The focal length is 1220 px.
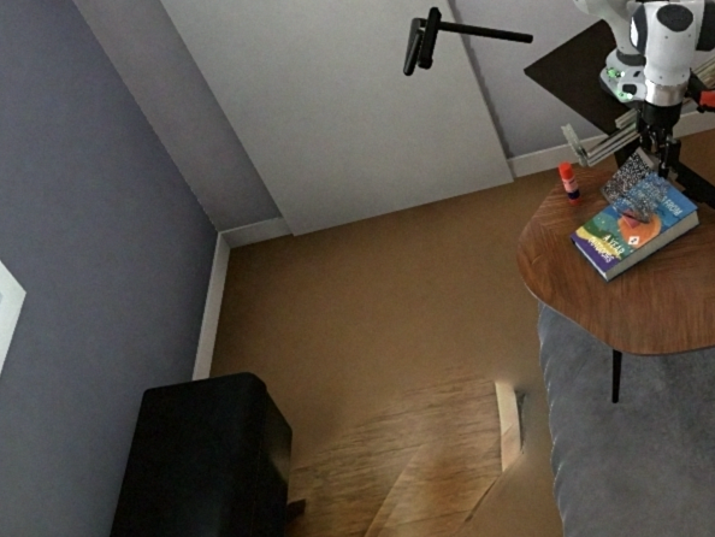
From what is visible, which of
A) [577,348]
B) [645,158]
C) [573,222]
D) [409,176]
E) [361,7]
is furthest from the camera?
[409,176]

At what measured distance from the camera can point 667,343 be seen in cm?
241.2

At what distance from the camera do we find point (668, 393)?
2.91 metres

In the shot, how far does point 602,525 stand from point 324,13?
6.337ft

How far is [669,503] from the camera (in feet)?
8.79

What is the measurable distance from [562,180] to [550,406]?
0.67 m

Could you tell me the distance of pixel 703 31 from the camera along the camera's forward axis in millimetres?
2387

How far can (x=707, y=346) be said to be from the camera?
2.37m

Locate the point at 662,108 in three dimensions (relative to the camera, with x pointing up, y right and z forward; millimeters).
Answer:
(313, 600, 2414)

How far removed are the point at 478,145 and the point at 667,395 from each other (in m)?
1.56

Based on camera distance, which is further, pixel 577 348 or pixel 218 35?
pixel 218 35

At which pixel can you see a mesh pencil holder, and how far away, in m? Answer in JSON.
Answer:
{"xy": [651, 159], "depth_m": 2.551}

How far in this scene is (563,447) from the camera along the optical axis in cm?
295.2

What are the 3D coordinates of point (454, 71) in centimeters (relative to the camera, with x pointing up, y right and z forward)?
(64.6, 31.8, 403.7)

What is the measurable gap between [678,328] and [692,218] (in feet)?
0.92

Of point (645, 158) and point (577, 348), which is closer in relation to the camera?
point (645, 158)

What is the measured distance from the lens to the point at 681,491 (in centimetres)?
269.0

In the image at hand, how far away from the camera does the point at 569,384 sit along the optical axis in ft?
10.00
